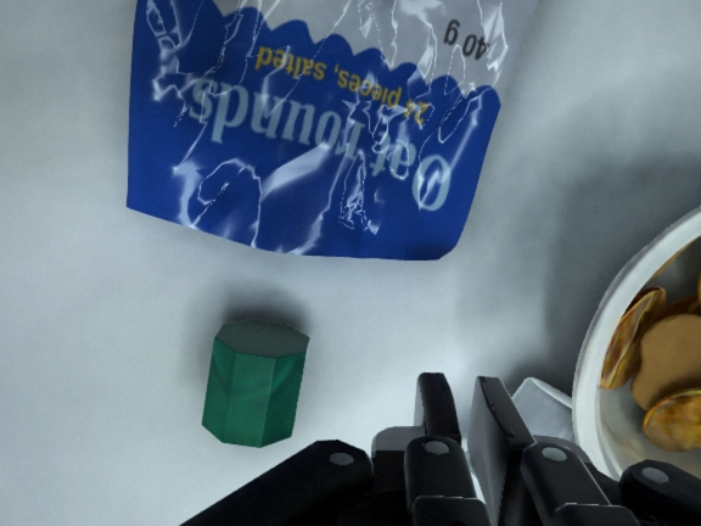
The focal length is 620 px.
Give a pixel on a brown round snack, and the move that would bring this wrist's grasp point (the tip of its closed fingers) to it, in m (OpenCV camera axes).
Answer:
[694,358], offset (0.117, 0.001, 0.087)

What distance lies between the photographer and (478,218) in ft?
0.86

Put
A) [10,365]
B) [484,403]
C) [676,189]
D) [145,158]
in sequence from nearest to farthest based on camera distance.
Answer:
[484,403], [145,158], [676,189], [10,365]

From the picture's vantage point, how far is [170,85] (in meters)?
0.21

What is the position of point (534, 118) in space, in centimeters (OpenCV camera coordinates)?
(7.6, -6.0, 25.2)

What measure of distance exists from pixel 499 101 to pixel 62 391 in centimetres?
22.6

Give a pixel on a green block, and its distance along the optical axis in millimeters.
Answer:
(253, 354), 240 millimeters

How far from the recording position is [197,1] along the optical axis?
0.19 metres

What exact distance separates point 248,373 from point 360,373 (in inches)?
2.35

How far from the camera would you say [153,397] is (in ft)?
0.94

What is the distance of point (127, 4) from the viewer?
0.24 m

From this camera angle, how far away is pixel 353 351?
27.9cm

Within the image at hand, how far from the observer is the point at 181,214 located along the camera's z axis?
223 mm

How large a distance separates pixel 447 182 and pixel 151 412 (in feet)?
0.55

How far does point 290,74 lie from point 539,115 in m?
0.11

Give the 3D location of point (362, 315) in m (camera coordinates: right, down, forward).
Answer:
(0.005, 0.023, 0.275)

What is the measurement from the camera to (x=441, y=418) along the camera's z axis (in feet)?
0.45

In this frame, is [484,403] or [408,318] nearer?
[484,403]

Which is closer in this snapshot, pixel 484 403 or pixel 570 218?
pixel 484 403
